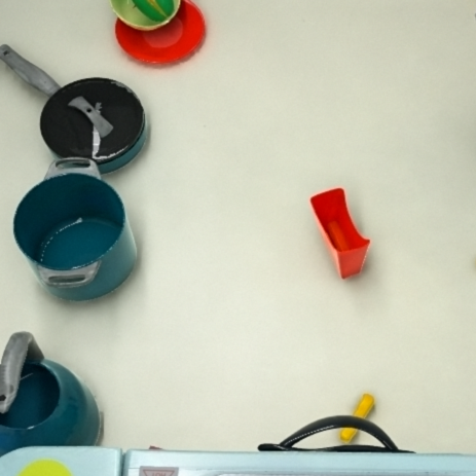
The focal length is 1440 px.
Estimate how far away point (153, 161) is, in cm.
157.7
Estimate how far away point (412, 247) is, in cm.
151.8
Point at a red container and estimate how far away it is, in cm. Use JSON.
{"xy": [345, 265], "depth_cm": 147.2}
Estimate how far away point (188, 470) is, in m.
1.20
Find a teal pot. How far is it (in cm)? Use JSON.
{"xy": [75, 205], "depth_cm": 152.5}
